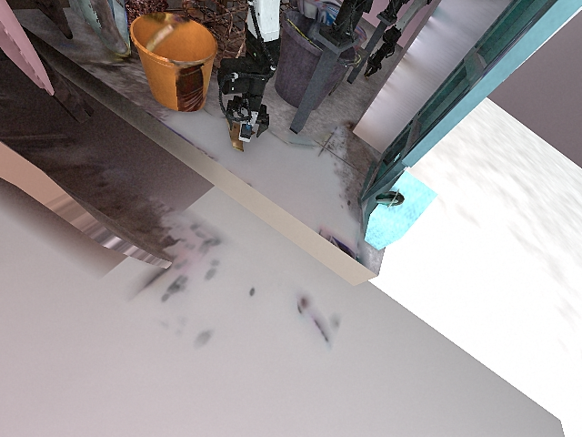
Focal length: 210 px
How far is the orange bucket at (x=182, y=72) from where the picture was taken?
0.59m
Compute the depth of the surface at (x=103, y=11) in camera coordinates.
0.60m
How far off is the surface at (x=441, y=82) from whoever took this picture?
0.81m
The surface at (x=296, y=102) is how far from the camera?
0.96m
camera to the surface at (x=268, y=76) distance pls
0.53m
what depth is the surface at (x=392, y=167) at
0.70m
Is distance camera to the surface at (x=436, y=68) smaller than 0.4m? (yes/no)
No
Tell me the distance between the camera and the surface at (x=310, y=238).
0.72m
